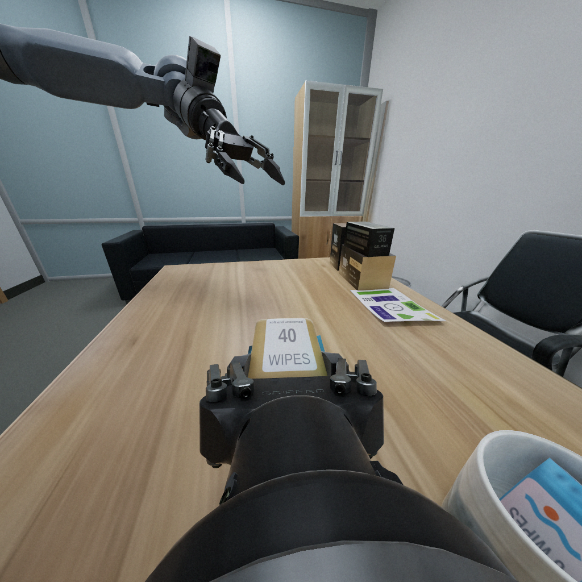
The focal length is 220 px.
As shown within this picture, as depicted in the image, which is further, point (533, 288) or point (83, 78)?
point (533, 288)

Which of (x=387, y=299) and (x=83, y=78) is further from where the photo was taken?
(x=387, y=299)

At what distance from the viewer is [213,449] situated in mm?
97

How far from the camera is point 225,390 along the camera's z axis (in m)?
0.108

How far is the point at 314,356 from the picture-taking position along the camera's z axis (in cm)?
19.8

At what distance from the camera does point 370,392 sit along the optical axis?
0.356ft

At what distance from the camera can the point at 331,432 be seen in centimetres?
6.4

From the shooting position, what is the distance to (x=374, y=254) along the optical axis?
577 mm

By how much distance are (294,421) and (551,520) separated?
21.9 cm

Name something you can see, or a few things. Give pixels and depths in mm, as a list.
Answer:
- white printed leaflet (387, 298): 573 mm
- box (375, 236): 555 mm

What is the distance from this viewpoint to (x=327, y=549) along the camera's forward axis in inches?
0.91

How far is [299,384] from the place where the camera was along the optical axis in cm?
12.4

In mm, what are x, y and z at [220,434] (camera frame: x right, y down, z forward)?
(-31, 62, 94)

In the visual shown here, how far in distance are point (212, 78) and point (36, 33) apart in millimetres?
262

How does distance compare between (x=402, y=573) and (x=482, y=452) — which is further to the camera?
(x=482, y=452)

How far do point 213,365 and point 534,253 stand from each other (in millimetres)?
1563

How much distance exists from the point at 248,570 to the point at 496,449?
9.63 inches

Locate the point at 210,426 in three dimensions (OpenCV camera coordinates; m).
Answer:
(-0.037, 0.062, 0.098)
